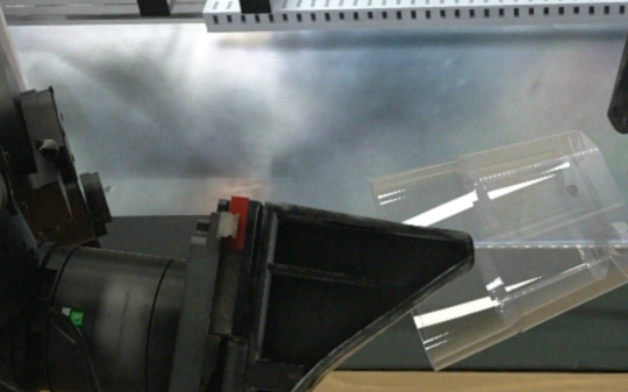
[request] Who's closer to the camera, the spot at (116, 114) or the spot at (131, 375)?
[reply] spot at (131, 375)
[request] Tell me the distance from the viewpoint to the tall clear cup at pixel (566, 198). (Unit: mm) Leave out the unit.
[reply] 469
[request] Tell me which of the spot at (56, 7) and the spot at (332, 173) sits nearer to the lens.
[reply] spot at (332, 173)
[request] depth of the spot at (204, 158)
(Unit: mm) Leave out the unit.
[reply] 1091
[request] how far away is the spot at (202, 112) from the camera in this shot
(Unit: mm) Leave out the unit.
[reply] 1143
